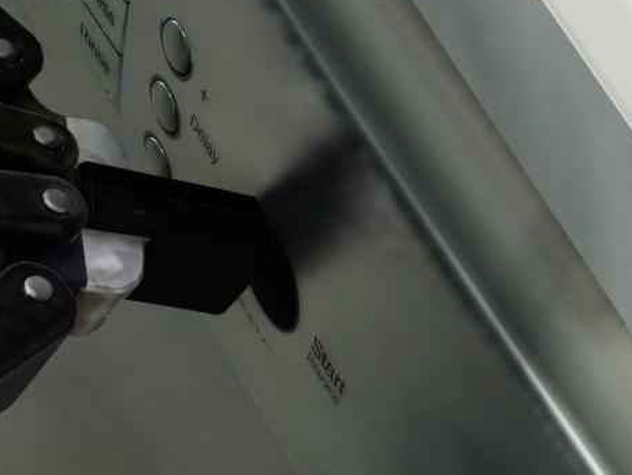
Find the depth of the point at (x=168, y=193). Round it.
About 43 centimetres.

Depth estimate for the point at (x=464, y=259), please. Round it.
About 40 centimetres.

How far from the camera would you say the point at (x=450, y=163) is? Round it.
About 40 centimetres.

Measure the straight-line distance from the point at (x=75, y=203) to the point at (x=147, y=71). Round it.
About 6 centimetres.

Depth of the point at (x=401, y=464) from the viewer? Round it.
About 43 centimetres.

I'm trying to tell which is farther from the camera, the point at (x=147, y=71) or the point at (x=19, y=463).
The point at (x=19, y=463).

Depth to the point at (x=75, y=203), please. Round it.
About 42 centimetres.

